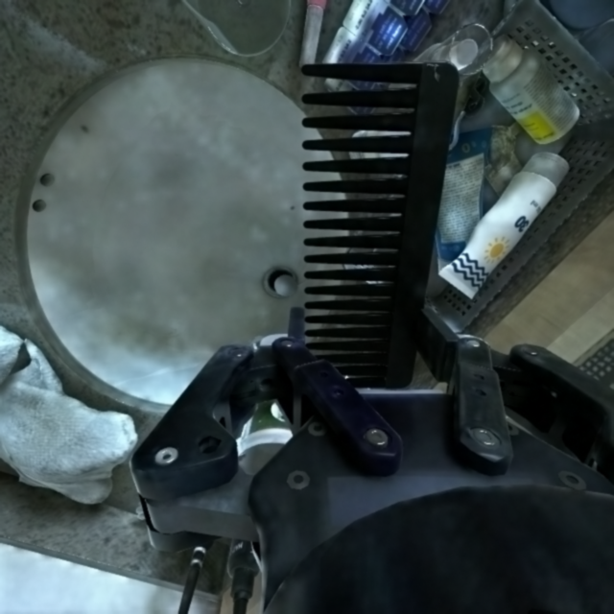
### Is the lip gloss seen at (319, 7) leftward or rightward of the gripper?
left

### Please say if the small bottle seen at (514, 65) is on the left or right of the tool.
right

### How far past the fingertips, in the pointing direction, is the lip gloss seen at (319, 7)?
16.4 centimetres

### Would you say the white towel seen at (68, 450) is left or right of the gripper?
left

### By how much should the gripper move forward to bring its tips level with the small bottle seen at (514, 65)?
13.8 centimetres

### What is the forward (approach-axis) distance from the jaw tips to the white towel seen at (68, 450)?
13.9 centimetres

